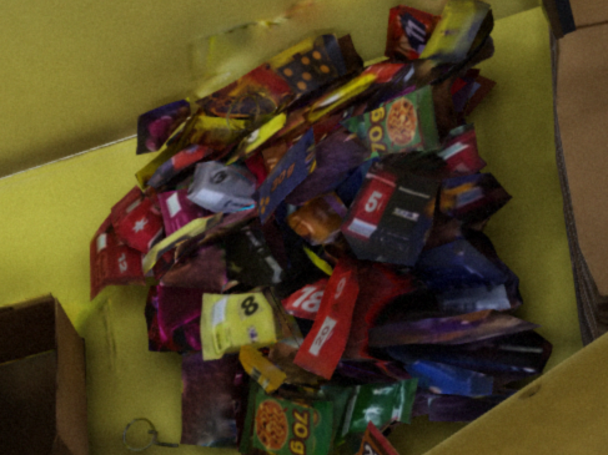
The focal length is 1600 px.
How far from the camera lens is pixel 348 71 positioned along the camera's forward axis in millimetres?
1091

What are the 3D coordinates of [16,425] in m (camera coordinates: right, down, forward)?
(-0.191, 0.132, 1.058)

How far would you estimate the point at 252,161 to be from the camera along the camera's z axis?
3.506 feet

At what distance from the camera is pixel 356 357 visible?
0.946 metres

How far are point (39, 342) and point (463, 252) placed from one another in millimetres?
301

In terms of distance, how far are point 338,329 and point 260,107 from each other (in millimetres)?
204

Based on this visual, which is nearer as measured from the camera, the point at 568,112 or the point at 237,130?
the point at 568,112

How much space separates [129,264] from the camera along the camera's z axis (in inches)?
42.13

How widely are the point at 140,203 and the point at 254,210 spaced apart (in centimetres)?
8.8

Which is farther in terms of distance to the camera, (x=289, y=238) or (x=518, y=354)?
(x=289, y=238)

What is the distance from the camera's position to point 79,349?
41.97 inches

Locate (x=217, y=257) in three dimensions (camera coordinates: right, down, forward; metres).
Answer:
(-0.056, 0.019, 1.035)

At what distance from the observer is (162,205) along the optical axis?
3.522ft

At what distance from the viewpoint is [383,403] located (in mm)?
942

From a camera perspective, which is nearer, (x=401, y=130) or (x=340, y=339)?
(x=340, y=339)

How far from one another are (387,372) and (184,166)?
226 mm

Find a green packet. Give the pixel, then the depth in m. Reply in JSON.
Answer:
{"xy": [398, 394], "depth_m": 0.939}

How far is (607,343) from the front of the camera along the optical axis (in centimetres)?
39.4

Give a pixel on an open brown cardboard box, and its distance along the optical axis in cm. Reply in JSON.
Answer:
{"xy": [10, 434], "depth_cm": 105.5}
